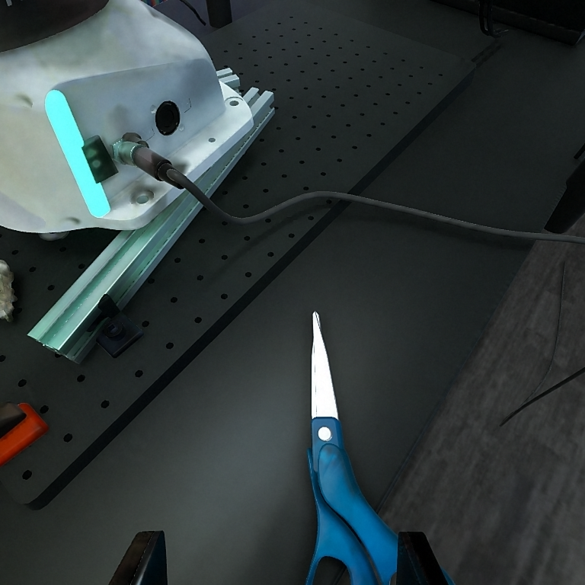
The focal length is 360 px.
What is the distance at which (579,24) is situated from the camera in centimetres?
48.0

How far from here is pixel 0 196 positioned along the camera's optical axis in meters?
0.228

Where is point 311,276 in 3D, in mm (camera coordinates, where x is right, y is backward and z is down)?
(16, -287, -13)

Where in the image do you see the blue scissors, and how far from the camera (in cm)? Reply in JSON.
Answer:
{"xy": [340, 494], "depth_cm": 19.8}

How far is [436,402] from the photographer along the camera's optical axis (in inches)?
9.26

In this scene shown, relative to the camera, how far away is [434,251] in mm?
303

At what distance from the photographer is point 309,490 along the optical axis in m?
0.207

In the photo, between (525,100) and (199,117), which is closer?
(199,117)

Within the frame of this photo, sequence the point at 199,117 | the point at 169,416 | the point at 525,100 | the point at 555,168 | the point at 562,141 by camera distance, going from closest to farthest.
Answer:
the point at 169,416
the point at 199,117
the point at 555,168
the point at 562,141
the point at 525,100

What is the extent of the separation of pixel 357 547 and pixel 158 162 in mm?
237

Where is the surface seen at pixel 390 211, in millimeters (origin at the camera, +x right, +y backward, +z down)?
(90, -327, -74)

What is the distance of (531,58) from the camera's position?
1.587 ft

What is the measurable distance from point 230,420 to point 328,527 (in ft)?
0.270

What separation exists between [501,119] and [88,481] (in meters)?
0.510

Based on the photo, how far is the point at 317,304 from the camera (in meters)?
0.274

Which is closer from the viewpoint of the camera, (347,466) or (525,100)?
(347,466)

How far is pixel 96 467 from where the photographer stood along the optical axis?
0.696 ft

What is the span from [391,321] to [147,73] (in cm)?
23.4
